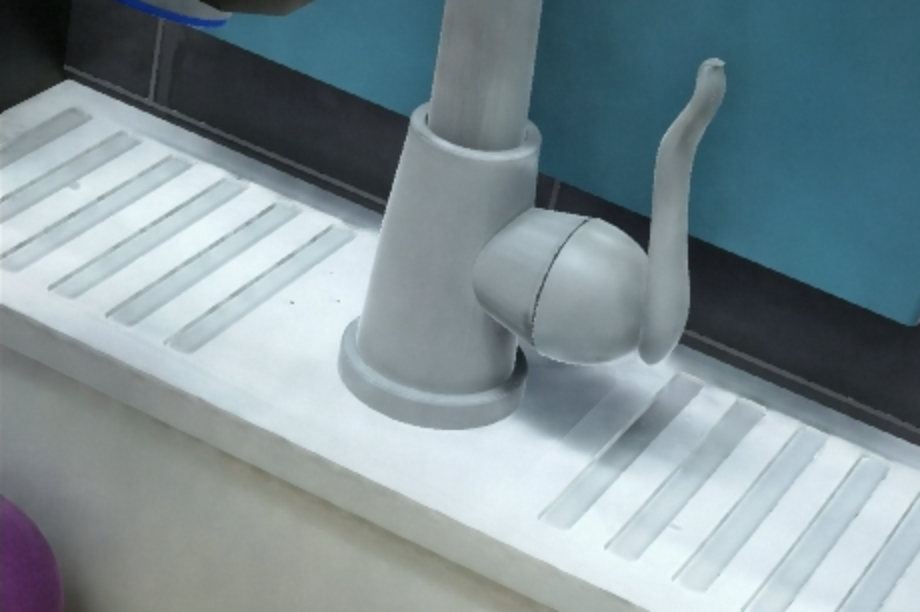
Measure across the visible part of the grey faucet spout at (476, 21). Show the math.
True size ~ 2.2 cm
Edge pixels: (444, 17), (537, 29)
Size in pixels = sqrt((537 - 444)**2 + (29 - 17)**2) = 94 px
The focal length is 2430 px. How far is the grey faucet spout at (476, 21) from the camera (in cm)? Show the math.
Depth = focal length * true size / size in pixels = 2430 * 2.2 / 94 = 56.9 cm
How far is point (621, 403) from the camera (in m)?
0.641
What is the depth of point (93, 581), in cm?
65.3
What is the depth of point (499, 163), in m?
0.587
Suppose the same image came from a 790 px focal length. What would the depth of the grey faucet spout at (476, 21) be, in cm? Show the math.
Depth = focal length * true size / size in pixels = 790 * 2.2 / 94 = 18.5 cm
